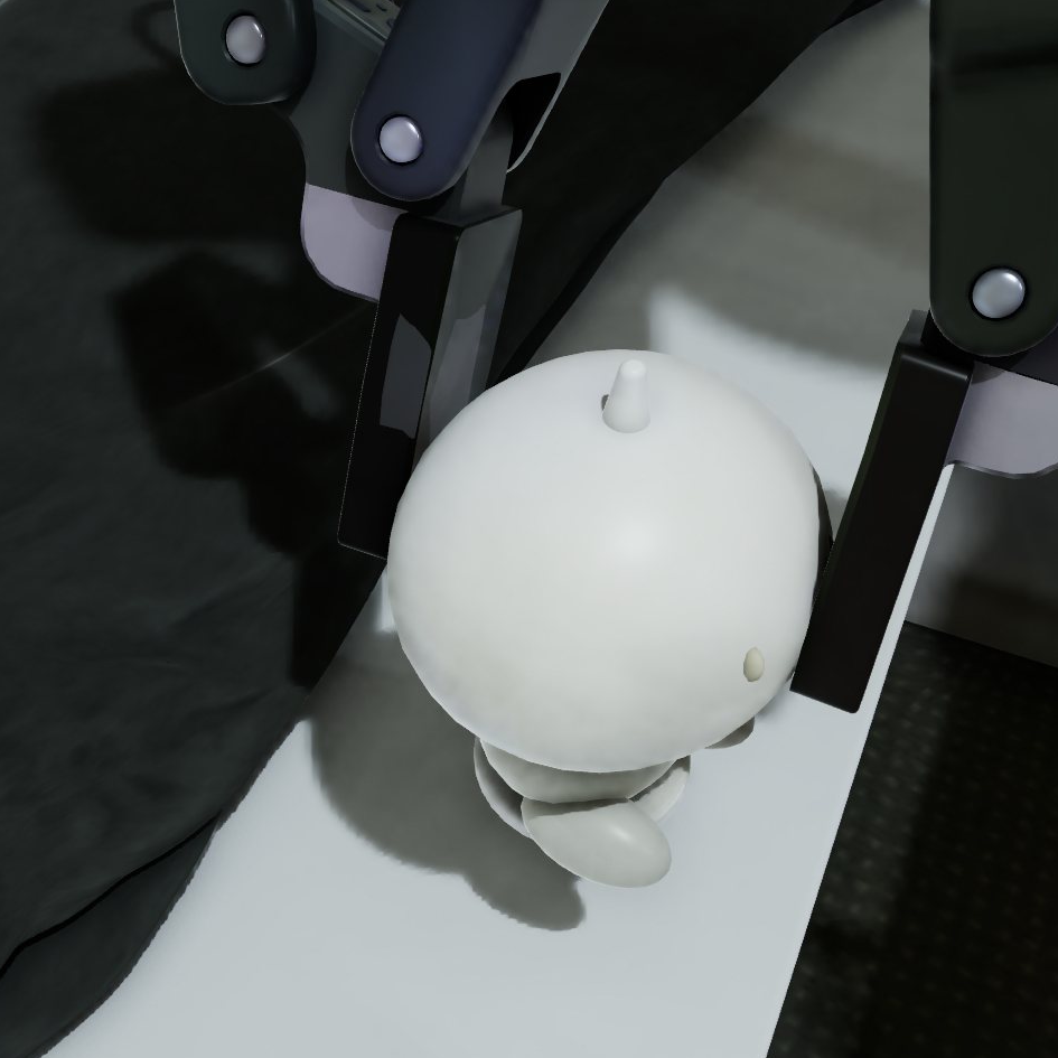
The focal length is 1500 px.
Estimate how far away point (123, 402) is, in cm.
27.1
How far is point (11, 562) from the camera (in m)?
0.23
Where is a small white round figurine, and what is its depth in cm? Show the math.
Pixel: (523, 543)
Edges: (412, 473), (770, 700)
Apparent span = √((770 - 412)² + (700 - 473)²) = 424 px
Real span ≈ 4.4 cm
Depth = focal length · real span / apparent span = 1500 · 4.4 / 424 = 15.6 cm
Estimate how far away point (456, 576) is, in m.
0.15
